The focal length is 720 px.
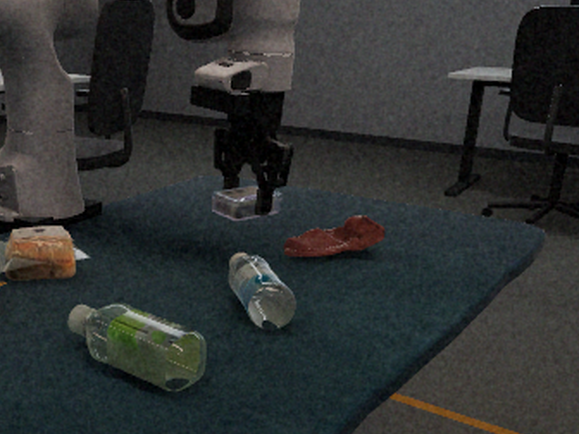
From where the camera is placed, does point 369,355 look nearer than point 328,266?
Yes

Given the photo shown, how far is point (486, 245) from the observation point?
1.223 meters

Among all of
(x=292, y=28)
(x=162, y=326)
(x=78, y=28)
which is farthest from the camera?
(x=78, y=28)

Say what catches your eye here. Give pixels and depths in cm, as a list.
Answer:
- packaged bread (56, 252): 92.4 cm
- reddish cloth (348, 235): 115.5 cm

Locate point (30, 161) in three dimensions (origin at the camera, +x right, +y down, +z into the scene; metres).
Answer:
(-0.414, -0.091, 1.115)

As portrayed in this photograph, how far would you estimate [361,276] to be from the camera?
3.399ft

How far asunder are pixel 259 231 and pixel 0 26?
1.691 feet

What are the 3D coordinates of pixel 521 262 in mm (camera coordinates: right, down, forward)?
(339, 71, 1157)

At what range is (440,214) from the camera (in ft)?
4.581

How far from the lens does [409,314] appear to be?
3.005 feet

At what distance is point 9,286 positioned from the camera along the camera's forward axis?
89.4 centimetres

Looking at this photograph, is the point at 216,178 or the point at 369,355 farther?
the point at 216,178

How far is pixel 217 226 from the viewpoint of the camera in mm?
1227

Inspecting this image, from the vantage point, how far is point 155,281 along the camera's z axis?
37.57 inches

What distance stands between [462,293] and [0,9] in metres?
0.746

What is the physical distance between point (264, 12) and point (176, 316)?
39.1 centimetres

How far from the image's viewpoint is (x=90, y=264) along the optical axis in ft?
3.279

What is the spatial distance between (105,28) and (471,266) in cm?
207.0
